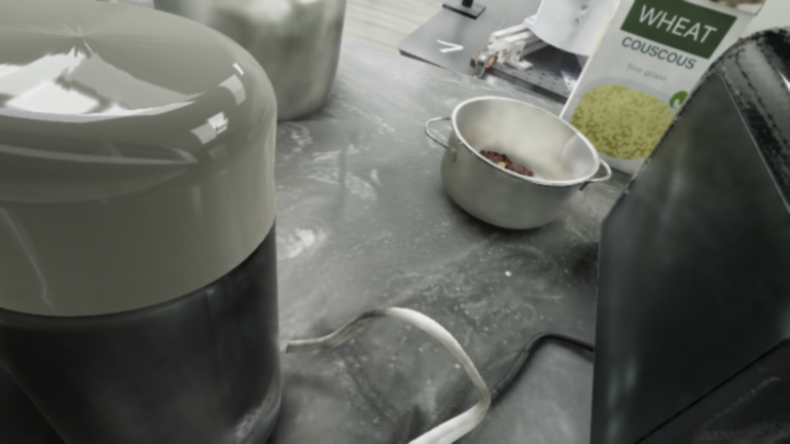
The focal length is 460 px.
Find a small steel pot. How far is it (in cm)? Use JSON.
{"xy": [535, 137], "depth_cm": 41.0}
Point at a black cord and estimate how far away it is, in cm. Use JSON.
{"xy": [538, 336], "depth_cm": 28.5}
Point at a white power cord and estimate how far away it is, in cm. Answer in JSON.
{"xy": [424, 322], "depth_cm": 19.2}
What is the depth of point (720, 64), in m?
0.25
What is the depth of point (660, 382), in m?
0.18
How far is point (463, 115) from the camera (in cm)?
38.1
